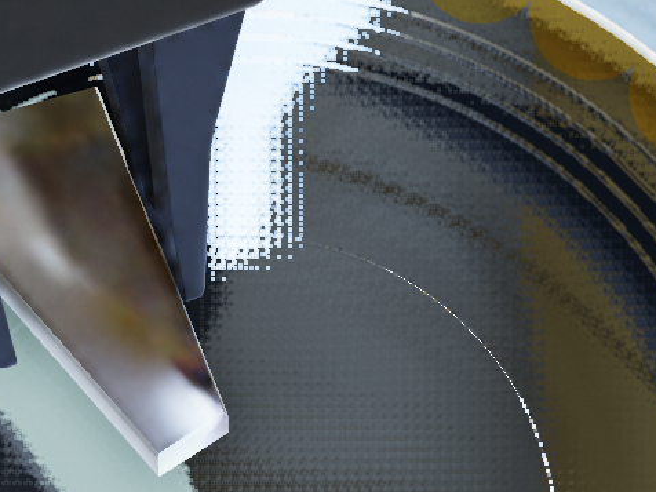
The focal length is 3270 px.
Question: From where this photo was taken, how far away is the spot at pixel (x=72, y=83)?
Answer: 56.3 centimetres.

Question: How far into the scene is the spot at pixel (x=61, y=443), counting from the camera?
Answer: 55.0 centimetres.

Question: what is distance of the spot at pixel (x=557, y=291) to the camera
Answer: 55.9 centimetres.

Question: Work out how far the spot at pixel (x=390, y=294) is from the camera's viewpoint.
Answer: 56.1 centimetres.

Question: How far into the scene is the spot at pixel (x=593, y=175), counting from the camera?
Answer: 56.0 centimetres.

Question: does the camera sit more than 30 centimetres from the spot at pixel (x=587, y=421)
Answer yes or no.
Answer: Yes.

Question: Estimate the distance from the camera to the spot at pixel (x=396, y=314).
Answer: 56.0 centimetres.

